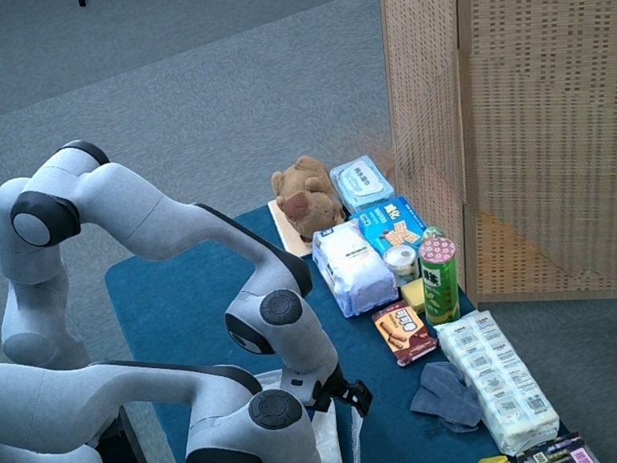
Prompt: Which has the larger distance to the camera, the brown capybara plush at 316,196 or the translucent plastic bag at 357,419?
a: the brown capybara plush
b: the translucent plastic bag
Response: a

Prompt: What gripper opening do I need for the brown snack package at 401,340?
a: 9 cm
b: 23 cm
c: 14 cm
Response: a

